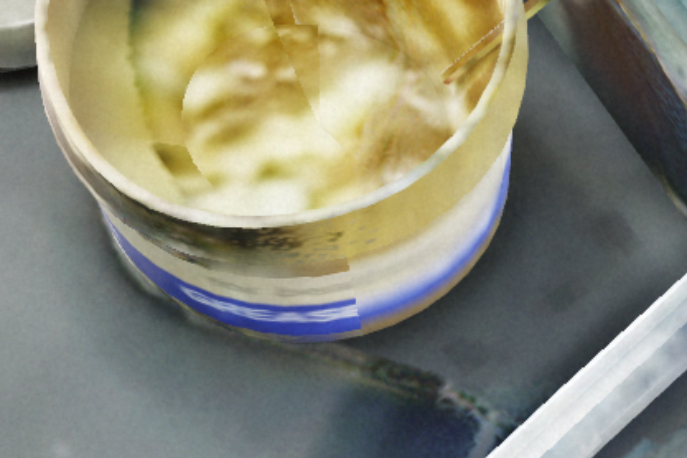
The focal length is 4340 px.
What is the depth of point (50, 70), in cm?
106.6
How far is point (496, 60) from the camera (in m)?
1.104
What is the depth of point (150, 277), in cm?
112.0
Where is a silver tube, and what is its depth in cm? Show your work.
Position in the image: (607, 384)
Edges: (552, 395), (601, 447)
Size in the image = sqrt((601 - 552)**2 + (447 - 395)**2) = 71 px
True size ~ 1.8 cm
Distance = focal length * true size / size in the image = 4340 * 1.8 / 71 = 110.0 cm
